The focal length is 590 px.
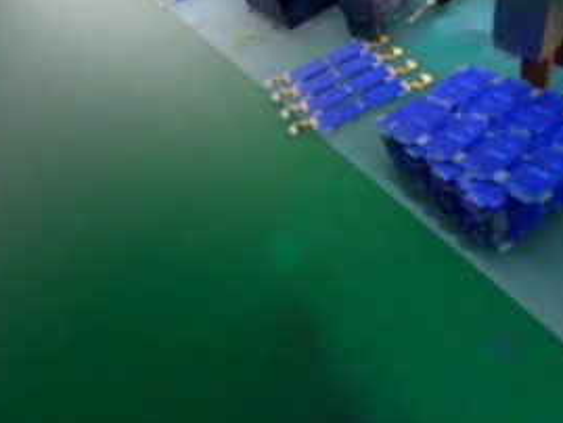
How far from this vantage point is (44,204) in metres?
0.761

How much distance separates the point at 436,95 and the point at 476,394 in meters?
0.274

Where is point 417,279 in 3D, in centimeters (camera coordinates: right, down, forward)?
(10.6, 5.3, 45.2)

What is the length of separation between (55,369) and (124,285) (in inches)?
3.55

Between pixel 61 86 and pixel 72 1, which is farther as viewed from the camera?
pixel 72 1

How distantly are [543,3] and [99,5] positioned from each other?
1.084m

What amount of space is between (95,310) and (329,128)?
29.1 cm

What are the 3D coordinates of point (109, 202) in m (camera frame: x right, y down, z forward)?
(-0.190, -0.011, 0.709)

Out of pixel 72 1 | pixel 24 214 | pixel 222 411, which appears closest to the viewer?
pixel 222 411

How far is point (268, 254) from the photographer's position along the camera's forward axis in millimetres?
541

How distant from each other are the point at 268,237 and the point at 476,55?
12.45 inches

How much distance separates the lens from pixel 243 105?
755mm

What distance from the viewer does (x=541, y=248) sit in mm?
424

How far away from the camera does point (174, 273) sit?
1.882ft

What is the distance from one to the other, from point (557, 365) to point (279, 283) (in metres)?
0.236

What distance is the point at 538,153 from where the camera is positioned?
0.416m

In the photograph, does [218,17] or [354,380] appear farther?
[218,17]

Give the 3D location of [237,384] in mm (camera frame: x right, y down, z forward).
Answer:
(-31, 128, 453)

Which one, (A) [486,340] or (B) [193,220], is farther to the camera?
(B) [193,220]

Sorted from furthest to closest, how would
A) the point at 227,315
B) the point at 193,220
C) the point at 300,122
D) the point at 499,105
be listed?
the point at 300,122 > the point at 193,220 > the point at 227,315 > the point at 499,105

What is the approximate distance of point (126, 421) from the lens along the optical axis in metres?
0.471

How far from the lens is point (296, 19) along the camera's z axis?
2.821ft

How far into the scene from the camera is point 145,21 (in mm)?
1112
